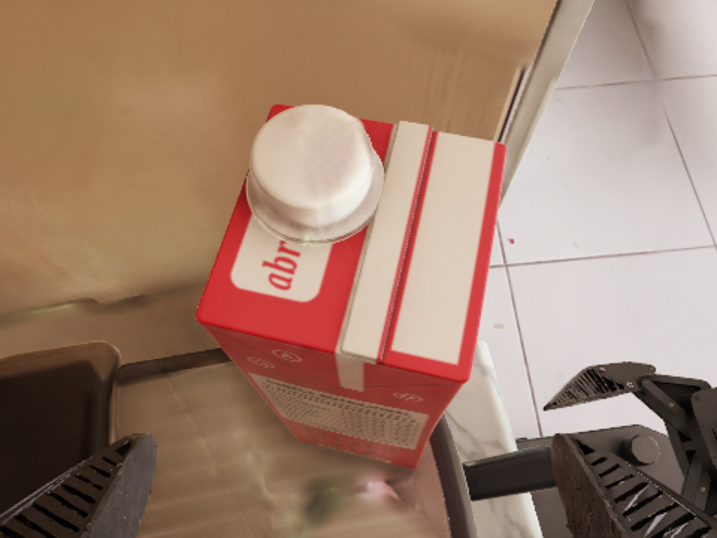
<question>So how far away from us is the red milk carton seen at <372, 351> in this picture?</question>
<answer>Somewhere near 13.3 centimeters.</answer>
<question>Identify the one closer to the camera: point <617, 332> or point <318, 389>.</question>
<answer>Point <318, 389>, by the look of it.</answer>
<question>Which one is more distant from the lens: point <265, 35> or point <29, 206>?</question>
<answer>Point <29, 206> sits farther back.</answer>
<question>Would point <256, 377> be farther from the viewpoint than the tall panel seen at <548, 75>? Return a boolean.</question>
<answer>false</answer>
<question>Give an estimate of the distance between the tall panel seen at <548, 75> and the red milk carton seen at <372, 351>.</question>
<answer>Estimated: 19.5 centimeters.</answer>
<question>What's the camera depth reading for point <165, 296>?</question>
<answer>Close to 40.1 centimeters.</answer>
